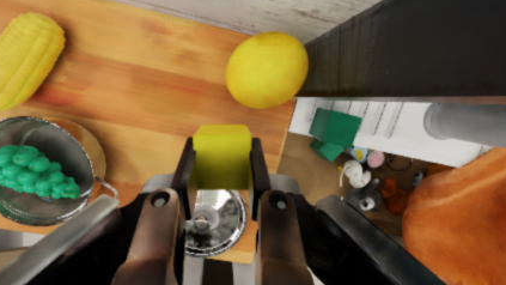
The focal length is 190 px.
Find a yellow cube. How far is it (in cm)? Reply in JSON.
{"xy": [213, 162], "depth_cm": 9.3}
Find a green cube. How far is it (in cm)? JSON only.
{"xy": [329, 125], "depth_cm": 16.6}
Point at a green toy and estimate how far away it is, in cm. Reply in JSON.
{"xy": [12, 174], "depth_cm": 15.4}
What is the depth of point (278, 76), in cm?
12.6
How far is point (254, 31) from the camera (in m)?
0.167
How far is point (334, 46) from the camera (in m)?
0.122
